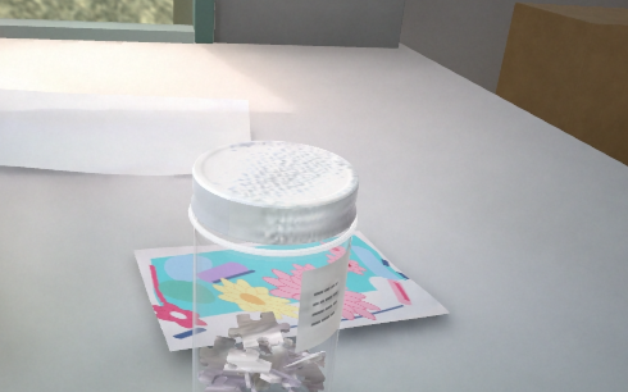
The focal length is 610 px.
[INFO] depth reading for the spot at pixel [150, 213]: 42.6 centimeters
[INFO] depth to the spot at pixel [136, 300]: 33.3 centimeters
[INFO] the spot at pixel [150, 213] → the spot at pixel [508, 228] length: 25.9 centimeters
